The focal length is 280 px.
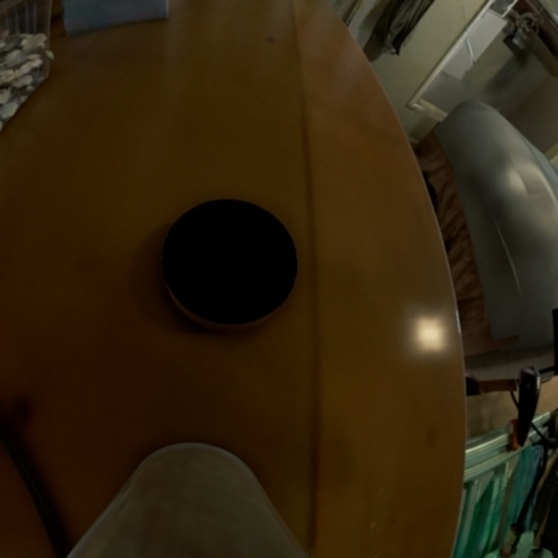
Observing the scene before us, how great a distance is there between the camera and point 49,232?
0.272 feet

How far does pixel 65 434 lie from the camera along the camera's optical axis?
6.2 centimetres

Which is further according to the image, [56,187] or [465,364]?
[465,364]

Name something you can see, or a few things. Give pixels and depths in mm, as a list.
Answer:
- power cord (11, 445): 47 mm

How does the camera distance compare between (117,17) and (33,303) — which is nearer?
(33,303)

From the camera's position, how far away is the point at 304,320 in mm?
98

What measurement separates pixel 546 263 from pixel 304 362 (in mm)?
1339

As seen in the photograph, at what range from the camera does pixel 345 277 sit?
0.359ft

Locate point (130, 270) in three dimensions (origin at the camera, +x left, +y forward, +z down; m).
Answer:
(0.052, 0.088, -0.003)

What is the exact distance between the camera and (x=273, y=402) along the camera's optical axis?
0.279ft

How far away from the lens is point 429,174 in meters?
1.632

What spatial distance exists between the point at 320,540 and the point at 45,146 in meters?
0.213

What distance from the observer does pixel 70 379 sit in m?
0.069

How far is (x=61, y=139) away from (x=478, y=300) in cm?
157.7

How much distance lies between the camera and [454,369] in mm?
108

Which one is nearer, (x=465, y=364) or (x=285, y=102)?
(x=285, y=102)

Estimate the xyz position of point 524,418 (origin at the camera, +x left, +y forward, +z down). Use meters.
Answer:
(-0.295, 0.208, 0.168)

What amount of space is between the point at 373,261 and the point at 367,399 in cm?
5.8
